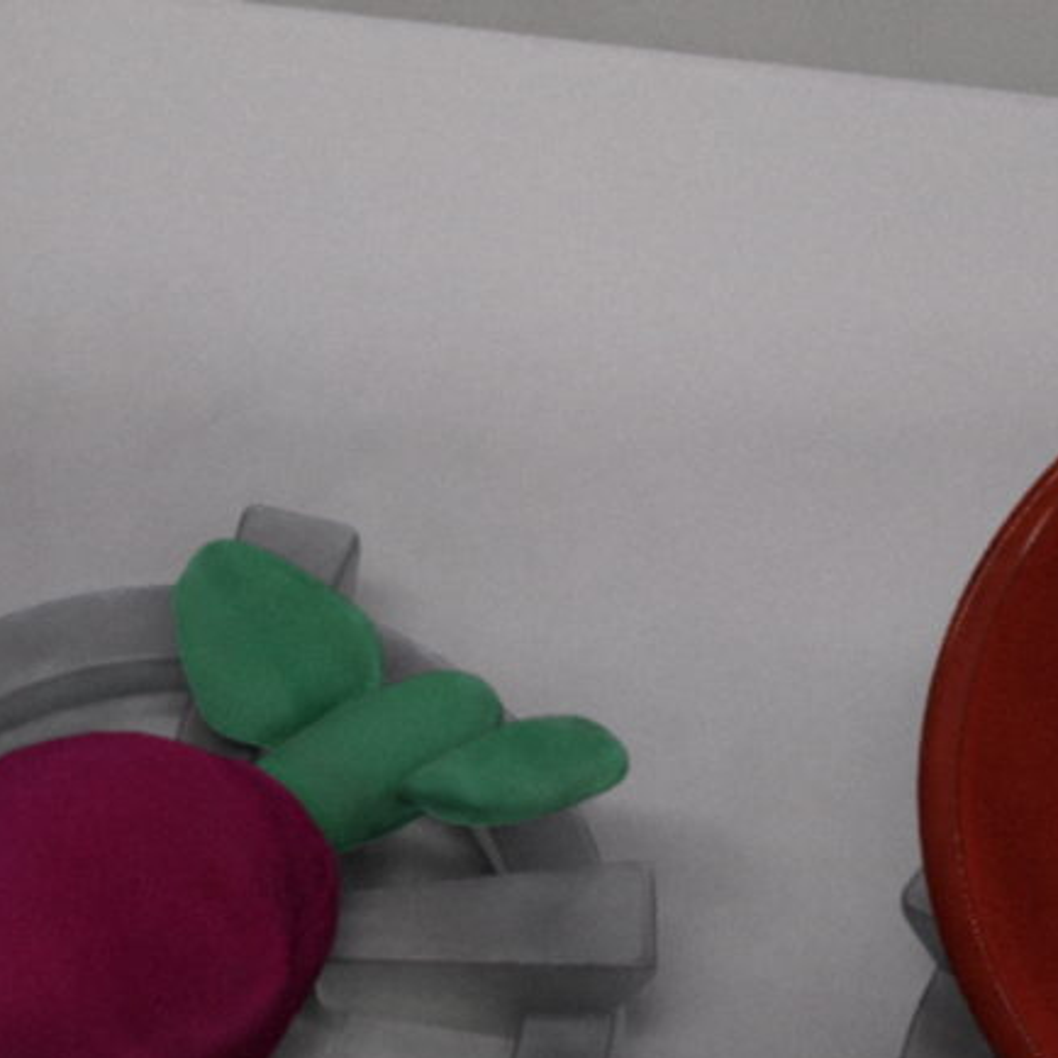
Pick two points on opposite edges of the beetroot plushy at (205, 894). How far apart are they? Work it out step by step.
Physical span ~ 4.9 cm
Edge pixels: (75, 733), (300, 1011)
Apparent span = sqrt((300 - 75)**2 + (1011 - 733)**2) = 358 px
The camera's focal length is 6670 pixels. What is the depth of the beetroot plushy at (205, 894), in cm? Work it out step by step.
Distance = focal length * physical span / apparent span = 6670 * 4.9 / 358 = 91.3 cm
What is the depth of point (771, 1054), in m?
0.936
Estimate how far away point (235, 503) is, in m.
0.990
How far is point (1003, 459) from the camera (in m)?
0.985
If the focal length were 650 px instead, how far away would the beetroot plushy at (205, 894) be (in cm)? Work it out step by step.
Distance = focal length * physical span / apparent span = 650 * 4.9 / 358 = 8.9 cm
